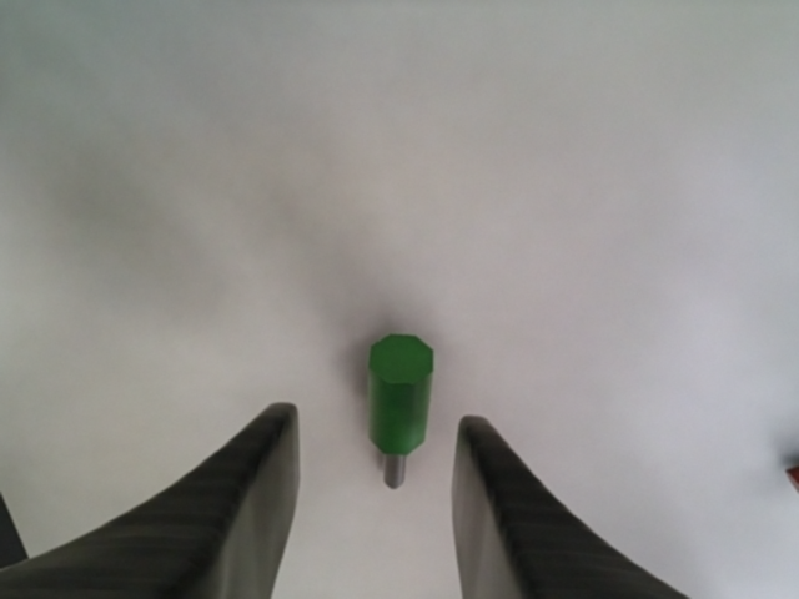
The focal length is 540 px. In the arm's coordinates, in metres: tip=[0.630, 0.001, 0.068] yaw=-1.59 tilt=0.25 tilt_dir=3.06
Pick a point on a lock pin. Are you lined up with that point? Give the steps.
Lock pin: pixel (405, 355)
Spot straight below the gripper: (378, 418)
Gap right in the image ≈ 0.005 m
Gap up in the image ≈ 0.016 m
Image right, in the arm's axes = (cos(yaw), sin(yaw)) = (cos(-1.59), sin(-1.59)) = (-0.019, -1.000)
Image up, in the arm's axes = (-sin(yaw), cos(yaw)) = (1.000, -0.019)
Move = gap right × image right + gap up × image up = 0.005 × (-0.019, -1.000) + 0.016 × (1.000, -0.019) = (0.016, -0.005) m
Target = tip + move = (0.630, 0.001) + (0.016, -0.005) = (0.646, -0.004) m
Length of the move = √(0.016² + (-0.005)²) = 0.017 m
Lined up (within 0.02 m)? 0.017 < 0.02, so yes
